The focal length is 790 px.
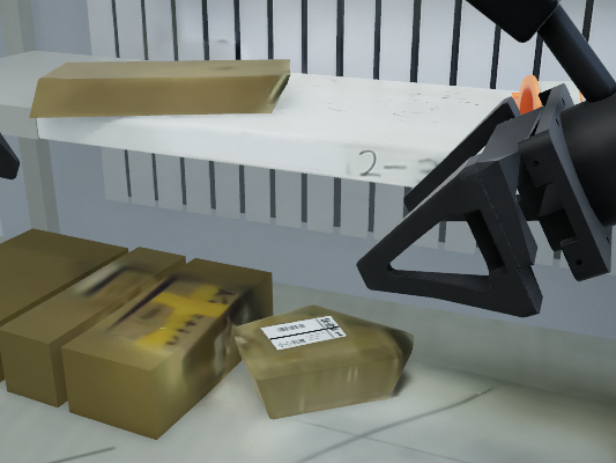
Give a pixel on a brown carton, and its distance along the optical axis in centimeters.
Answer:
(221, 85), 119.4 centimeters

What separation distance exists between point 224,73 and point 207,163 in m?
0.447

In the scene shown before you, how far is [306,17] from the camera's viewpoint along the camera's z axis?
147.4 centimetres

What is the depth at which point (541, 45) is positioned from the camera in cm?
133.9

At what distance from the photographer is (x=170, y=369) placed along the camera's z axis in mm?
1253

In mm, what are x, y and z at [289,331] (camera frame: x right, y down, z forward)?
(-32, 171, 1356)

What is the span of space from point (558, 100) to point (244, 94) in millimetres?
867

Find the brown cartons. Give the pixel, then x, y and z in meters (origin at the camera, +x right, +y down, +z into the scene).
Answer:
(180, 311), at (-0.223, 0.141, 1.382)

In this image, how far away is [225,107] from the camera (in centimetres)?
118.3

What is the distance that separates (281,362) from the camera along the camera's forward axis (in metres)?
1.275

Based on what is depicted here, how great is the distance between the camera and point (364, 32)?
4.695 feet

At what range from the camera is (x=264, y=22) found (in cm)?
149.6

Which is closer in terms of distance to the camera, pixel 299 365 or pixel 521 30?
pixel 521 30

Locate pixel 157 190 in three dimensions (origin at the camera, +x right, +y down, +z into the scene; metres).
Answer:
(-0.328, -0.090, 1.722)

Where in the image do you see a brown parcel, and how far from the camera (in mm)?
[308, 342], 1326 mm

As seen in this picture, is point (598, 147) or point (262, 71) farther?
point (262, 71)

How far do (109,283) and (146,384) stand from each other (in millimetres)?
333

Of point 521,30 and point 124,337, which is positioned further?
point 124,337

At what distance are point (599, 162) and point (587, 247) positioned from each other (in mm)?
37

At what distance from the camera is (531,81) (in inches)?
37.48
